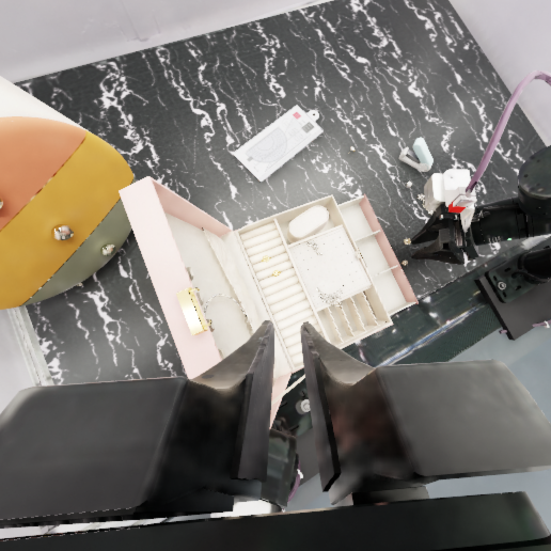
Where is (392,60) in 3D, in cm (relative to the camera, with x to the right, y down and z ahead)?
(28.1, -50.8, 51.8)

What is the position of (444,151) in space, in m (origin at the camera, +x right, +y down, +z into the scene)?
(0.384, -0.280, 0.481)

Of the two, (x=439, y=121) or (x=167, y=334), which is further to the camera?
(x=439, y=121)

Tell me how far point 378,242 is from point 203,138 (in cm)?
40.0

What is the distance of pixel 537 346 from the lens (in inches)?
16.28

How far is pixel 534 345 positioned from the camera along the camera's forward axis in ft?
1.358

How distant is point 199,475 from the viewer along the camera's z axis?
3.7cm

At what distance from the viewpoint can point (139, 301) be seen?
427 millimetres

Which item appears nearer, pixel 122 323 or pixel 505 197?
pixel 122 323

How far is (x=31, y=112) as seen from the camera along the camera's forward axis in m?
0.245

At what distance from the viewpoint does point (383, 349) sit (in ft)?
1.365

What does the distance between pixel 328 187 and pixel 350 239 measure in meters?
0.161

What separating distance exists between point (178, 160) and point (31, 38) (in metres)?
0.309

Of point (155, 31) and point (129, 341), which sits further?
point (155, 31)

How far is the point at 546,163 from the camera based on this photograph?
0.670ft

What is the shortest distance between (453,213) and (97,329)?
549mm

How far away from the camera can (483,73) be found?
51.7cm

